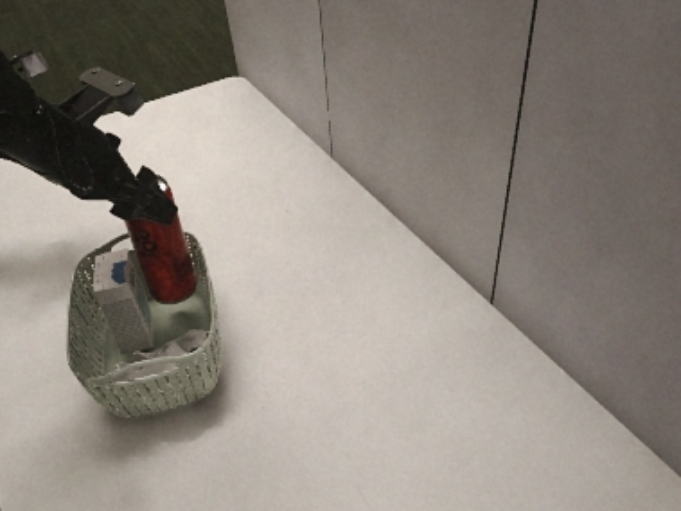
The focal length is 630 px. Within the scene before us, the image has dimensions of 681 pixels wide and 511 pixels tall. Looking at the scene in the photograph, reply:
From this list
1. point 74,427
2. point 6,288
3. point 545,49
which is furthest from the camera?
point 6,288

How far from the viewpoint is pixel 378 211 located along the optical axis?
93.9 centimetres

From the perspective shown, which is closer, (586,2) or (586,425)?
(586,2)

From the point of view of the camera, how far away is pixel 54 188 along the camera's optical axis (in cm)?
104.6

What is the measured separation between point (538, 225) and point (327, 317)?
0.280 metres

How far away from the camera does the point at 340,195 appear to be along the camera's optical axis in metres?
0.976

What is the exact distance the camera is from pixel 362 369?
722mm

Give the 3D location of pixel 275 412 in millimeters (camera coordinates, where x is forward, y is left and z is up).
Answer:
(686, 70, -171)

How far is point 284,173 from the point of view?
3.381ft

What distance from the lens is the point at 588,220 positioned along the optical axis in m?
0.578

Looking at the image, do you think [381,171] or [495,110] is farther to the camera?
[381,171]

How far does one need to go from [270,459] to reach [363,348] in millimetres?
173

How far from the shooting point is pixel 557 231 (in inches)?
24.47

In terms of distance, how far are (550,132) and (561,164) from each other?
3.1cm

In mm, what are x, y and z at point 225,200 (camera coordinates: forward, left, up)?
(986, 178, 85)

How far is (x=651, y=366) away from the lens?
0.578m

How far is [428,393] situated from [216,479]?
0.240m
